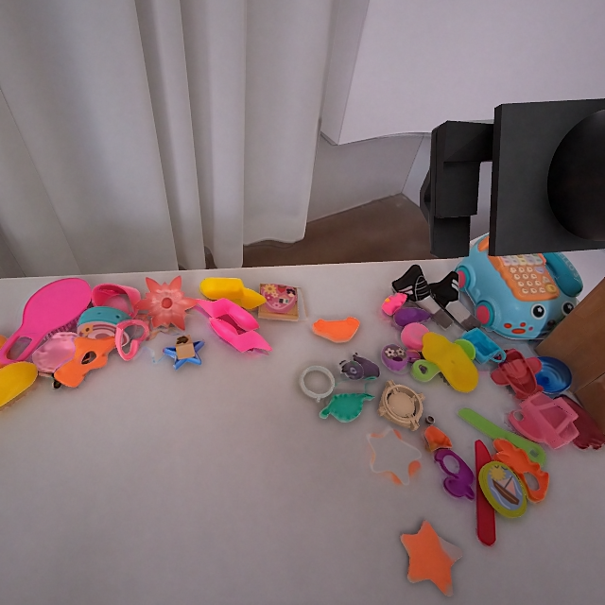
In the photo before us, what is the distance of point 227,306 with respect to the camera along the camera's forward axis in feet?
1.544

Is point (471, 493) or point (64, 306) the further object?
point (64, 306)

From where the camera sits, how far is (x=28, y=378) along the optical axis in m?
0.395

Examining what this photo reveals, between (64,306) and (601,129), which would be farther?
(64,306)

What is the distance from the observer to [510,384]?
487 millimetres

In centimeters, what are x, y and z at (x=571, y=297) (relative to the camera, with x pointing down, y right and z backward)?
(-0.7, 38.2, -52.8)

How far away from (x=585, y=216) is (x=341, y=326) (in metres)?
0.373

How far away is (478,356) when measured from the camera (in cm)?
51.6

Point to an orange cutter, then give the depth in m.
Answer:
(509, 455), 0.427 m

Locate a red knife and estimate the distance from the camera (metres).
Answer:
(485, 457), 0.425 metres

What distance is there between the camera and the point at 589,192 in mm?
145

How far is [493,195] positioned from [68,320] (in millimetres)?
466

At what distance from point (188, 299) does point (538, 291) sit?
0.479 metres

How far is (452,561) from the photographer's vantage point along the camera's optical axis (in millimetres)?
351

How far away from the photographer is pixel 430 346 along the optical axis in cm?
49.5

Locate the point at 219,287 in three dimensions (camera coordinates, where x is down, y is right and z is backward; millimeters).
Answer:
(-20, -111, -499)

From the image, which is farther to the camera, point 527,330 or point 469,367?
point 527,330

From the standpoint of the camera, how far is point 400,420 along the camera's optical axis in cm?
43.3

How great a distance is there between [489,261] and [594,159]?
0.443 metres

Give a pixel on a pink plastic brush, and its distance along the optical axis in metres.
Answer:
[45, 309], 0.451 metres

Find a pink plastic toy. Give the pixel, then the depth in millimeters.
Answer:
(542, 422), 455 millimeters
